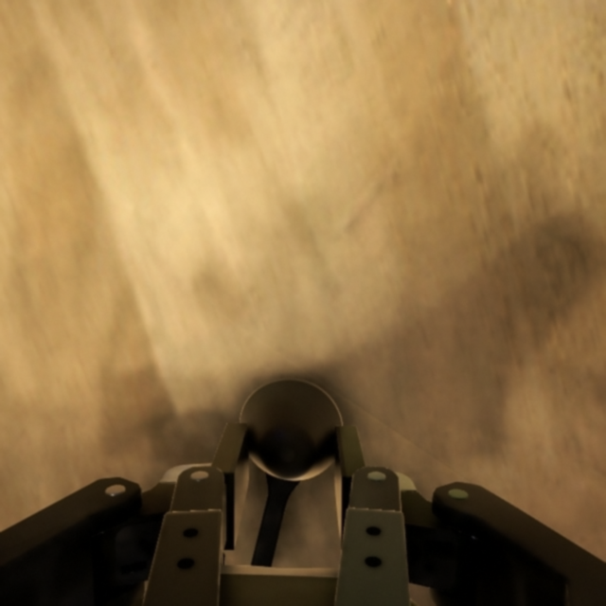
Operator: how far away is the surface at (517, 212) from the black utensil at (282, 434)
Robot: Approximately 105 millimeters.
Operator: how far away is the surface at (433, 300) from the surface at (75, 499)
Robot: Approximately 121 millimeters.
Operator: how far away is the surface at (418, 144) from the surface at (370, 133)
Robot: Approximately 16 millimeters.
